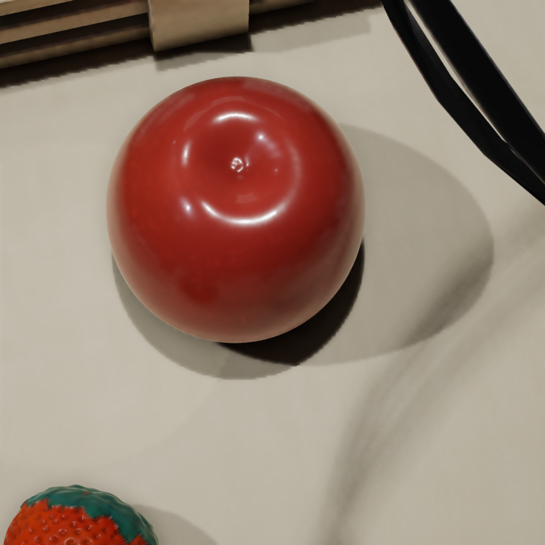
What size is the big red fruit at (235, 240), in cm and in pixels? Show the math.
Actual span ≈ 7.5 cm
Edge pixels: (235, 76), (235, 342)
Span in pixels = 342 − 76 = 266 px
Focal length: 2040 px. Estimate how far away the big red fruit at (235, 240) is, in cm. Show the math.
Depth = focal length × actual span / span in pixels = 2040 × 7.5 / 266 = 57.5 cm
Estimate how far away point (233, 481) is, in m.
0.60
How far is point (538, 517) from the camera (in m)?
0.60
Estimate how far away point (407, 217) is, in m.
0.62
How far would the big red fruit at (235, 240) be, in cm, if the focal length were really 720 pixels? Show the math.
Depth = focal length × actual span / span in pixels = 720 × 7.5 / 266 = 20.3 cm
